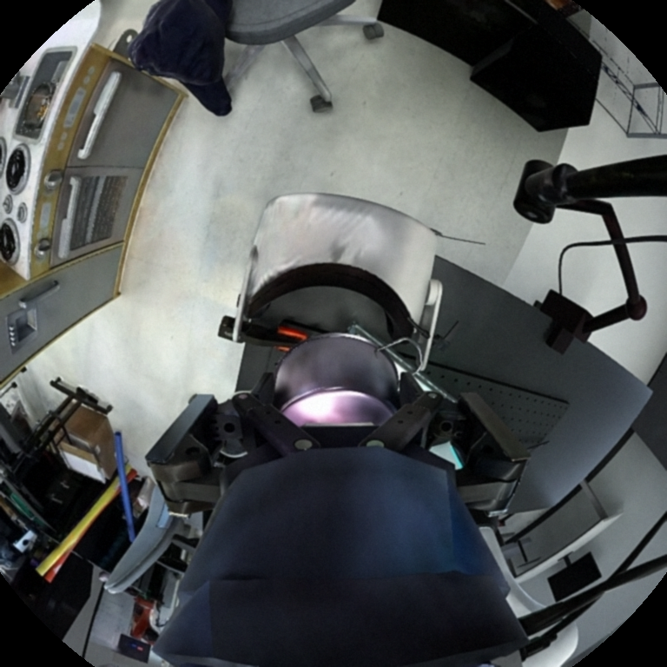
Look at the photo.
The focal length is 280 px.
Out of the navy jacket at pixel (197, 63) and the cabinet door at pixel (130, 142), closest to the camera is the navy jacket.
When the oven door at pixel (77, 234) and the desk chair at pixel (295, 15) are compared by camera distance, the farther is the oven door.
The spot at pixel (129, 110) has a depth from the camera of 0.48 meters.
